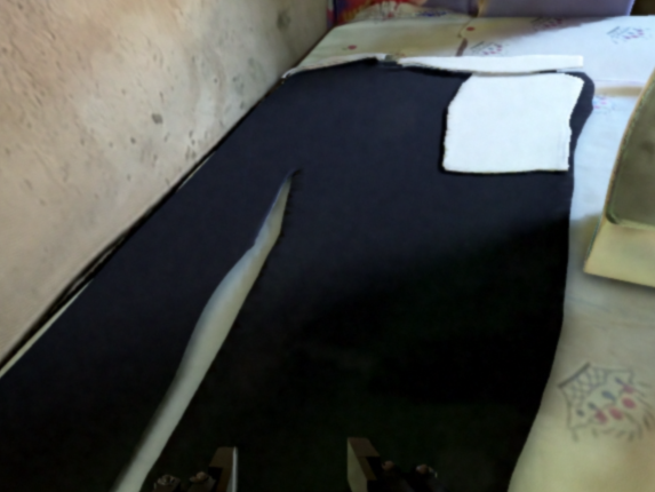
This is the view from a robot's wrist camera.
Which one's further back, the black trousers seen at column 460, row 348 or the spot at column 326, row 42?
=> the spot at column 326, row 42
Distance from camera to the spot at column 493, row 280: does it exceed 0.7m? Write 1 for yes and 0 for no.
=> 0
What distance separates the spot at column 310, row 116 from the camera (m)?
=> 0.594m
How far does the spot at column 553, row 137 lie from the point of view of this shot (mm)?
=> 495mm
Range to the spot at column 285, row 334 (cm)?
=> 34.8cm
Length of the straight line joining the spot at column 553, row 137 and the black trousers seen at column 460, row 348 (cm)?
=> 28.7cm
